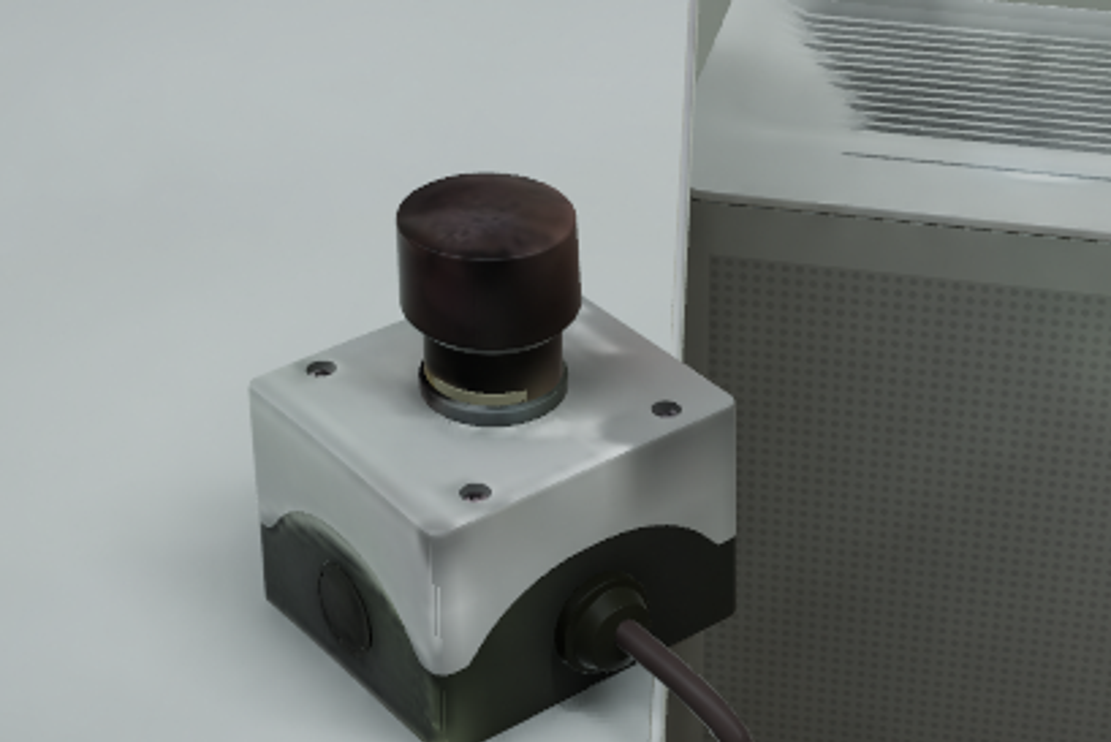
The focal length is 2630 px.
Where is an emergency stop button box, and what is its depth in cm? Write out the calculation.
Position in the image: (509, 447)
Opposite edges: (299, 628), (648, 339)
Apparent size = sqrt((648 - 299)^2 + (628 - 339)^2) = 453 px
Actual size: about 9.9 cm
Distance from the camera = focal length * actual size / apparent size = 2630 * 9.9 / 453 = 57.5 cm
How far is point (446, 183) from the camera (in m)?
0.539
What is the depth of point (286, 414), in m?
0.546
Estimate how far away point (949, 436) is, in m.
1.248
